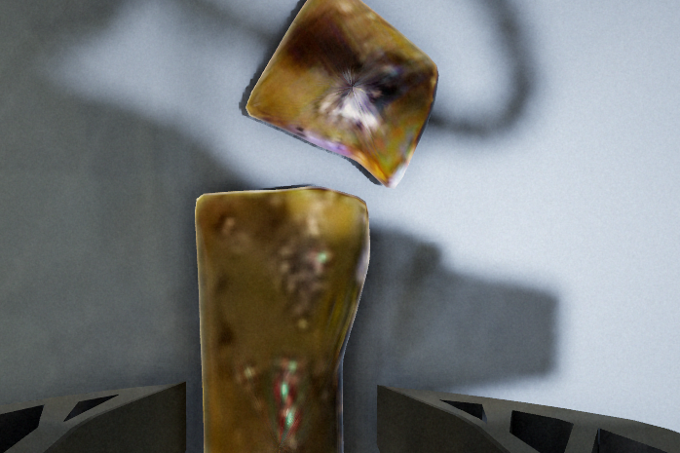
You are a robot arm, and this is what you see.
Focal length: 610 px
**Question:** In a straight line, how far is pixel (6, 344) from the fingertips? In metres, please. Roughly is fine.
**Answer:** The straight-line distance between the gripper tips and pixel (6, 344) is 0.05 metres.

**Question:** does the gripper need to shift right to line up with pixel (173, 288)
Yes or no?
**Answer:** no

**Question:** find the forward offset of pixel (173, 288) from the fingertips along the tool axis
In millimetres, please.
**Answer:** The forward offset of pixel (173, 288) from the gripper's fingertips along the tool axis is 5 millimetres.

